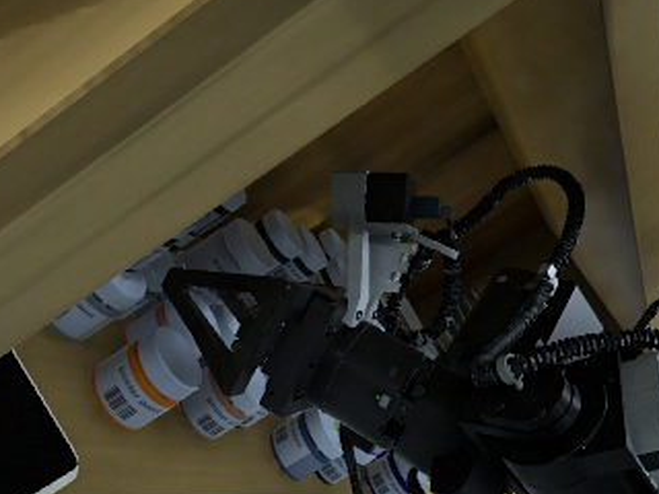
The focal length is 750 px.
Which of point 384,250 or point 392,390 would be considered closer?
point 392,390

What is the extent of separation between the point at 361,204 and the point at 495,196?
3.14 inches

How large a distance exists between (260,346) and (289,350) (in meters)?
0.015

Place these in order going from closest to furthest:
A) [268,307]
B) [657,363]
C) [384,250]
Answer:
[657,363]
[268,307]
[384,250]

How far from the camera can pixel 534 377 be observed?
1.124 ft

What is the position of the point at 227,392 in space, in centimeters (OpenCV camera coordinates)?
(-5.2, 7.5, 39.3)

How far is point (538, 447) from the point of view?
12.99 inches

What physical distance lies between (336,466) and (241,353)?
330 mm

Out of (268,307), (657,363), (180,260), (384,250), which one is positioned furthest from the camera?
(180,260)

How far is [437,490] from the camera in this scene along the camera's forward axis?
373 mm

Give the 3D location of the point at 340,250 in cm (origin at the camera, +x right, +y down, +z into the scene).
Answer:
(1.3, 0.3, 82.5)

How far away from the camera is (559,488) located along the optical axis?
1.081ft

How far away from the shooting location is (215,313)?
1.908 feet

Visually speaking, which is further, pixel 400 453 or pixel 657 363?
pixel 400 453

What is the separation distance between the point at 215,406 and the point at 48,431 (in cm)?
15.7

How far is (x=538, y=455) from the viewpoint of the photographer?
1.072ft

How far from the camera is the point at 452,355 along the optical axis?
0.442 m

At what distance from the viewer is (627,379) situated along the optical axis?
1.088 feet

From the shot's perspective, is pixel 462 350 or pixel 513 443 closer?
pixel 513 443

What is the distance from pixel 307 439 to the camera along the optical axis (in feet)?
2.059

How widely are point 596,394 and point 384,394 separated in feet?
0.366

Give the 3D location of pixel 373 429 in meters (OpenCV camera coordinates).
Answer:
(0.024, 0.097, 0.405)

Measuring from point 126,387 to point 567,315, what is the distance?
10.22 inches
